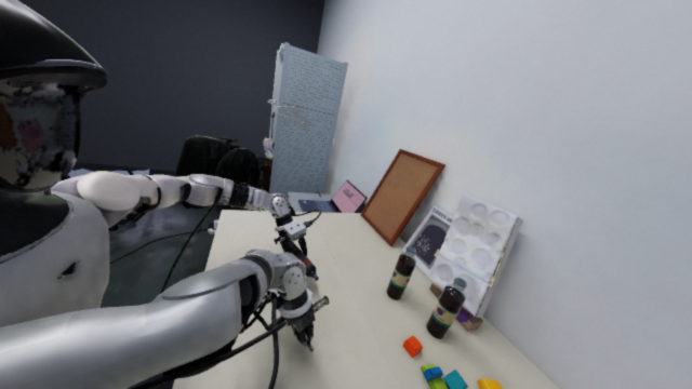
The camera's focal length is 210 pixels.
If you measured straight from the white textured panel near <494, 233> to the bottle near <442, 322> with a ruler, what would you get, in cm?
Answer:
Roughly 28.5 centimeters.
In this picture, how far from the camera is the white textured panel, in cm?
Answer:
Roughly 59.1 centimeters.
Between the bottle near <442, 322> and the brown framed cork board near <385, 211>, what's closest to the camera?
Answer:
The bottle.
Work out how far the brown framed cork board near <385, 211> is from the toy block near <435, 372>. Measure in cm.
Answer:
Roughly 66.2 centimeters.
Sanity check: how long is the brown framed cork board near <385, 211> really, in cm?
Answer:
Roughly 41.9 centimeters.
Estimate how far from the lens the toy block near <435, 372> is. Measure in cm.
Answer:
Roughly 44.0 centimeters.
